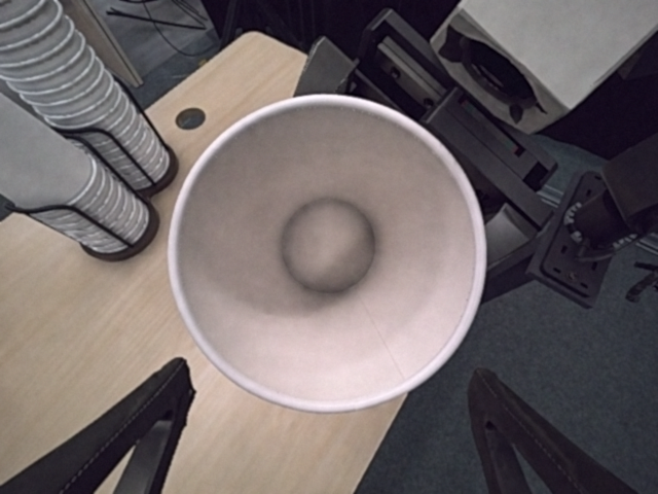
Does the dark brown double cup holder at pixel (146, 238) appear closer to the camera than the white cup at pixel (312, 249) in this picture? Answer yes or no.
no

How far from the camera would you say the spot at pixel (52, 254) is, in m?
Estimated at 0.417 m.

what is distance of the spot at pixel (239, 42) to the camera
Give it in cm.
I'd estimate 59.8 cm.

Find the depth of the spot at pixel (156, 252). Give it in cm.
Maybe 41.8 cm.

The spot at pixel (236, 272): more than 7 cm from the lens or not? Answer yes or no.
yes

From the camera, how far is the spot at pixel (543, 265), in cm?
39.7 cm from the camera.

